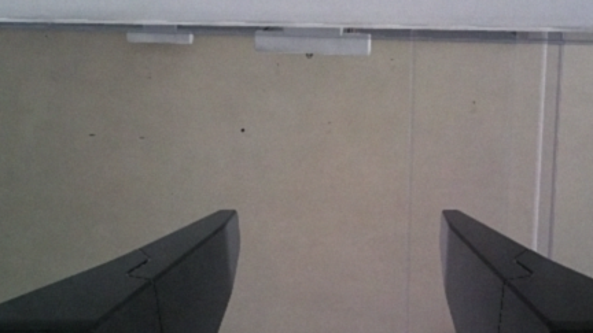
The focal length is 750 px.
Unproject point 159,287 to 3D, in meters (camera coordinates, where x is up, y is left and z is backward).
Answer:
(-0.020, 0.022, -0.128)

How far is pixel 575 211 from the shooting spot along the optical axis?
1.175 feet

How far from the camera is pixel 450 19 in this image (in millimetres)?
126

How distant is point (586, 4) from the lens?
0.122 m

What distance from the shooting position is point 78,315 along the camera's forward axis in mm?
110

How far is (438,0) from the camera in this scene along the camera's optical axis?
0.126m

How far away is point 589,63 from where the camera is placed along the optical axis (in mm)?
345

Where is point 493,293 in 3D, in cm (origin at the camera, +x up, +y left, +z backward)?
(-2.2, -3.4, -12.7)

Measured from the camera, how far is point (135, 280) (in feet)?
0.410

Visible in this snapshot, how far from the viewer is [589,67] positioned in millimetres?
346

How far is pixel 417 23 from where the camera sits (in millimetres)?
127
